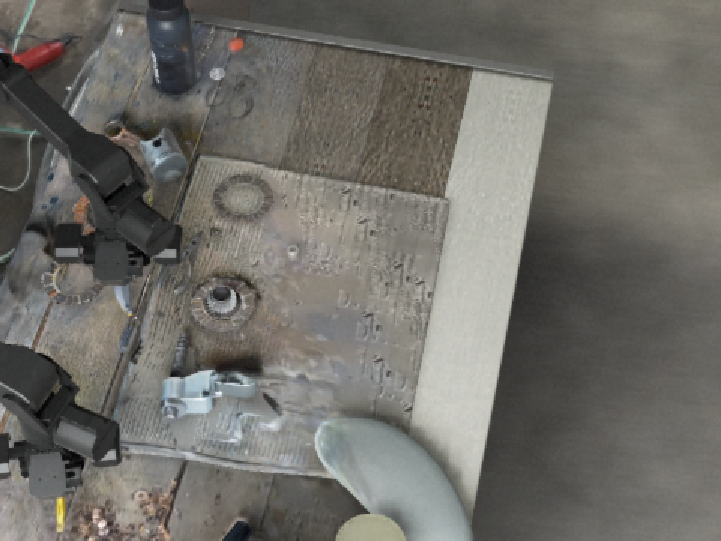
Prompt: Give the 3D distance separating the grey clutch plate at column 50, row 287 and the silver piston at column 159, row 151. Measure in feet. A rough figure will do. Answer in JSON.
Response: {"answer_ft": 1}

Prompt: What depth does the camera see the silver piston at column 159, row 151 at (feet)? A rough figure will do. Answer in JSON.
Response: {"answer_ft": 8}

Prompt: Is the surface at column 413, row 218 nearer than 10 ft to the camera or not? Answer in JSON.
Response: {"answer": true}

